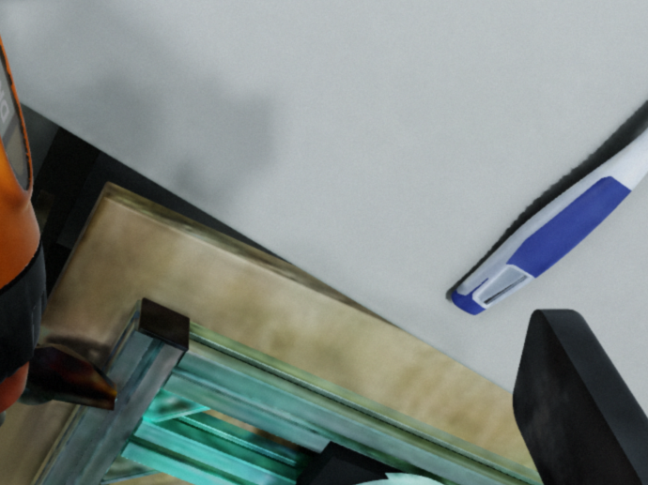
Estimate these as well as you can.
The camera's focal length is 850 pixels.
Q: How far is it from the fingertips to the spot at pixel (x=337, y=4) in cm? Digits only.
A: 26.7
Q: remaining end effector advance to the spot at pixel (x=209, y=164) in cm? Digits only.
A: 25.8
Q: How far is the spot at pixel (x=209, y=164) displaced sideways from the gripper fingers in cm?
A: left: 0.4
